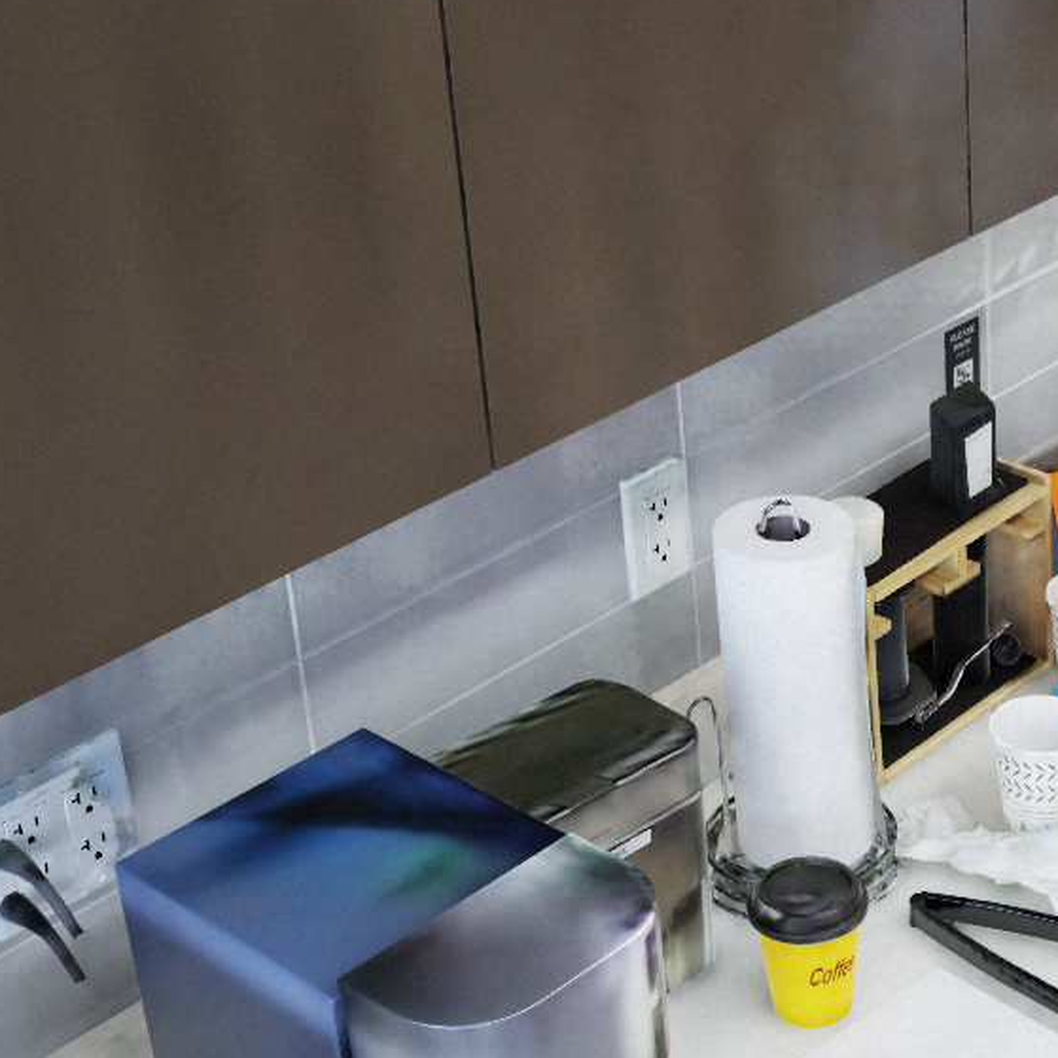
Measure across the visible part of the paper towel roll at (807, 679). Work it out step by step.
Physical size ≈ 11.0 cm
Edges: (725, 687), (864, 675)
Apparent size = √((864 − 725)² + (687 − 675)²) = 140 px
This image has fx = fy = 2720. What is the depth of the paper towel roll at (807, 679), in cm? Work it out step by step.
Depth = focal length × physical size / apparent size = 2720 × 11.0 / 140 = 213.7 cm
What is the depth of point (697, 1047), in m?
2.048
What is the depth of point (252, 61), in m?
1.377
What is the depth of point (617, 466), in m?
2.192
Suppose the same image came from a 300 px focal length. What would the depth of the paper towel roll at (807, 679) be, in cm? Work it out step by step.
Depth = focal length × physical size / apparent size = 300 × 11.0 / 140 = 23.6 cm
